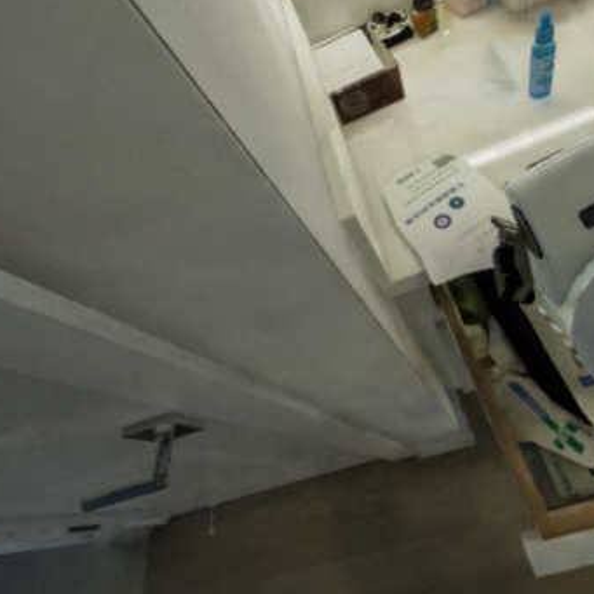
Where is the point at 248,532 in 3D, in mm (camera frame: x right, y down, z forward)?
(-129, 698, 1405)

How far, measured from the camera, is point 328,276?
26.3 cm

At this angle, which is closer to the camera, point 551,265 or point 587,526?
point 551,265

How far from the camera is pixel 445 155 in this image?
1.562ft

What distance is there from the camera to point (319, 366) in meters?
0.429

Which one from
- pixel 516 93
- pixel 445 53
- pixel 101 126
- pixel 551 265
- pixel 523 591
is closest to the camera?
pixel 101 126

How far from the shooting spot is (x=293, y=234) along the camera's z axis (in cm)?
21.6

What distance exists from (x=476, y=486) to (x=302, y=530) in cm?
55.5

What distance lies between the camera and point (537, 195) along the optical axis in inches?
6.24

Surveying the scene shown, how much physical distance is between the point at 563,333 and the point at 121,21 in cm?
24.0

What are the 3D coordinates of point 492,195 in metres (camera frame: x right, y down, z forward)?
(0.260, -0.142, 0.418)

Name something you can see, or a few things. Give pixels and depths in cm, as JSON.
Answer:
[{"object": "blue plastic bottle", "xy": [537, 74], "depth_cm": 40.6}]

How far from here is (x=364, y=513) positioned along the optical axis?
1250 mm

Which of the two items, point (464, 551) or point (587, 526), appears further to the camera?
point (464, 551)

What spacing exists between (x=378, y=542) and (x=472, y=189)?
1.121 m

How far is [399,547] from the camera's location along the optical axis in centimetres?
117.8

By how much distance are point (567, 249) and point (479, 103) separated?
47.2cm

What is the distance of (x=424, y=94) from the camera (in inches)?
21.62
